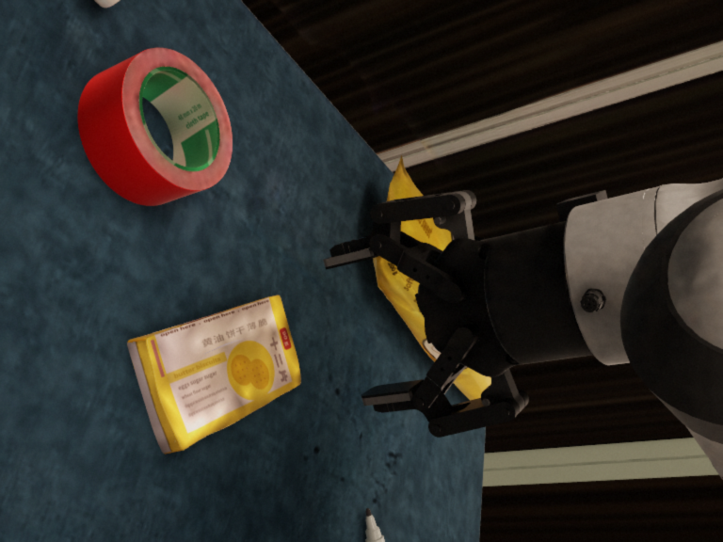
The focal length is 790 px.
Query: Is point (194, 412) nearer to the point the photo was taken from than point (484, 215)? Write 1 for yes and 0 for no.
Result: 1
Query: Depth estimate for the red tape roll at (119, 103), please.
Result: Looking through the camera, the red tape roll at (119, 103) is about 505 millimeters away.
Query: Tell me the distance between the camera and point (214, 365).
Result: Along the camera's viewing axis, point (214, 365) is 571 millimeters out.
